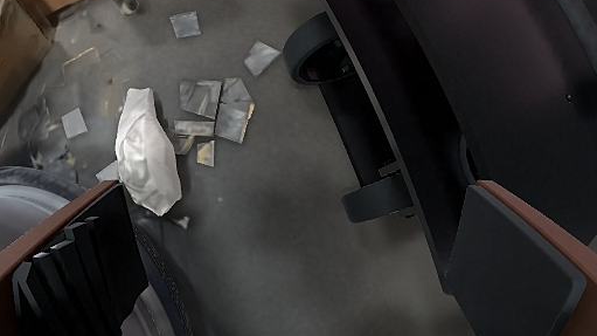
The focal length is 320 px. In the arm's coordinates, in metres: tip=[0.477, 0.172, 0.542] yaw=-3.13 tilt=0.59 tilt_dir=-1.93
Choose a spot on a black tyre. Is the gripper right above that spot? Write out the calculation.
Black tyre: at (178, 315)
Going straight down, the gripper lands at: (231, 243)
Gap right in the image ≈ -0.074 m
Gap up in the image ≈ -0.095 m
Image right, in the arm's axes = (cos(yaw), sin(yaw)) = (cos(-3.13), sin(-3.13)) = (-1.000, -0.012)
Image up, in the arm's axes = (-sin(yaw), cos(yaw)) = (0.012, -1.000)
Move = gap right × image right + gap up × image up = -0.074 × (-1.000, -0.012) + (-0.095) × (0.012, -1.000) = (0.073, 0.096) m
Target = tip + move = (0.477, 0.172) + (0.073, 0.096) = (0.550, 0.268) m
Distance to move = √(0.073² + 0.096²) = 0.121 m
Lined up (within 0.02 m)? 0.121 ≥ 0.02, so no
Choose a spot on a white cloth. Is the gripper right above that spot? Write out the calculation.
White cloth: at (151, 186)
Going straight down, the gripper lands at: (231, 243)
Gap right in the image ≈ -0.115 m
Gap up in the image ≈ 0.071 m
Image right, in the arm's axes = (cos(yaw), sin(yaw)) = (cos(-3.13), sin(-3.13)) = (-1.000, -0.012)
Image up, in the arm's axes = (-sin(yaw), cos(yaw)) = (0.012, -1.000)
Move = gap right × image right + gap up × image up = -0.115 × (-1.000, -0.012) + 0.071 × (0.012, -1.000) = (0.116, -0.070) m
Target = tip + move = (0.477, 0.172) + (0.116, -0.070) = (0.593, 0.102) m
Distance to move = √(0.116² + (-0.070)²) = 0.135 m
Lined up (within 0.02 m)? 0.135 ≥ 0.02, so no
